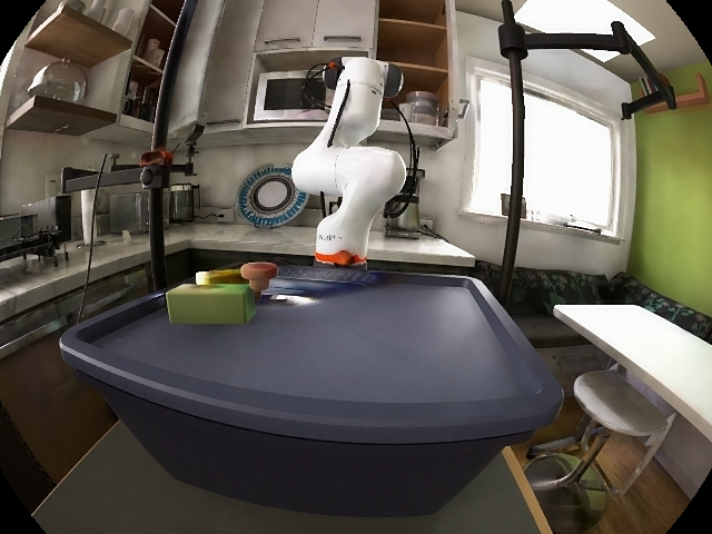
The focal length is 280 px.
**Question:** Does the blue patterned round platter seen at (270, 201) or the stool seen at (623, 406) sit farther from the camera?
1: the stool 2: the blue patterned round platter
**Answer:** 2

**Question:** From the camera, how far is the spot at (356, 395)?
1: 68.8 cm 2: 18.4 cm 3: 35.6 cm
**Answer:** 2

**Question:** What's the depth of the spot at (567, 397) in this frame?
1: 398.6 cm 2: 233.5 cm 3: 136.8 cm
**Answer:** 3

